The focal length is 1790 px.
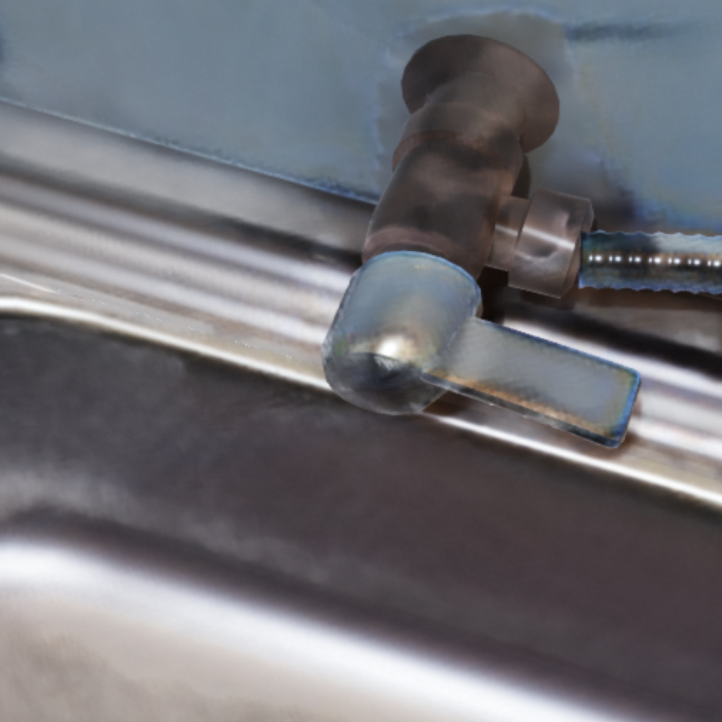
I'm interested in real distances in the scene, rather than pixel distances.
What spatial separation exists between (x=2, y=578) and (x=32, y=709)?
4.0 centimetres

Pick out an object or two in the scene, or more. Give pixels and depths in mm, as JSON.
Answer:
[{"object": "flexible faucet spout", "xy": [708, 254], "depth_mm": 385}, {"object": "chrome tap lever", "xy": [377, 353], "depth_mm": 365}]

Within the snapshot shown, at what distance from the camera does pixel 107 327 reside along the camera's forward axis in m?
0.46

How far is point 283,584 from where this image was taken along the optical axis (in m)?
0.51

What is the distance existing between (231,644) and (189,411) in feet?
0.26

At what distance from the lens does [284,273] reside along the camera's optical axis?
45.2 centimetres

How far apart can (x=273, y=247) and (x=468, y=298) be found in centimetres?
9.3

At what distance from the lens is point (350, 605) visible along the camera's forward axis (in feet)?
1.66

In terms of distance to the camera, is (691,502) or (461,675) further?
(461,675)

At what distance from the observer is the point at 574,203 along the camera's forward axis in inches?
15.57

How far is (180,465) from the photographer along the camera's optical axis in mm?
493

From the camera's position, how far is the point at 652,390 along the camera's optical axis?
1.439ft

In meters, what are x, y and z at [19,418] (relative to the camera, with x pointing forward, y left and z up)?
(0.493, 0.094, -0.016)

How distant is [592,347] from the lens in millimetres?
440

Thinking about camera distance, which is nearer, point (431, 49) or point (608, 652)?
point (431, 49)

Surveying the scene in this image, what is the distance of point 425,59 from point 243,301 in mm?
85

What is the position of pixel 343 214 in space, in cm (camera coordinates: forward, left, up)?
(45.8, 0.5, 3.8)

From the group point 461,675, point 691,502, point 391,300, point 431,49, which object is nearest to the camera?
point 391,300
